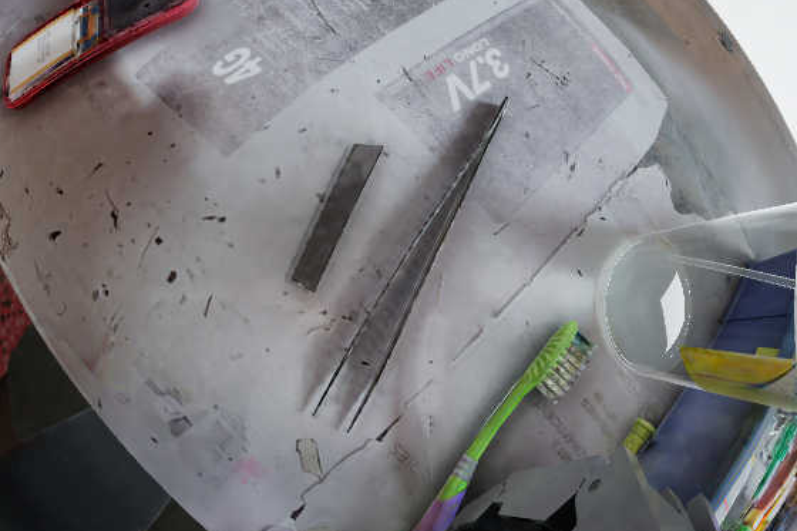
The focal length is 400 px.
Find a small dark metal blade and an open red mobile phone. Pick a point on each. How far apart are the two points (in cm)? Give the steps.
Small dark metal blade: pixel (330, 229), depth ≈ 14.1 cm
Open red mobile phone: pixel (84, 30), depth ≈ 11.4 cm
Gap across the image ≈ 16.0 cm
Depth gap = 14.1 − 11.4 = 2.7 cm
Straight-line distance = √(gap across the image² + depth gap²) = √(16.0² + 2.7²) = 16.2 cm
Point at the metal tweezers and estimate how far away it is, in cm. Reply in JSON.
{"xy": [433, 256], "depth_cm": 13.9}
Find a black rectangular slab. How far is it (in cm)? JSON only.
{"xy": [130, 6], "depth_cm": 11.5}
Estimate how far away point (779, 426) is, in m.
0.178
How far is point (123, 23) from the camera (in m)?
0.115
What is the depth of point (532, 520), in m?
0.091
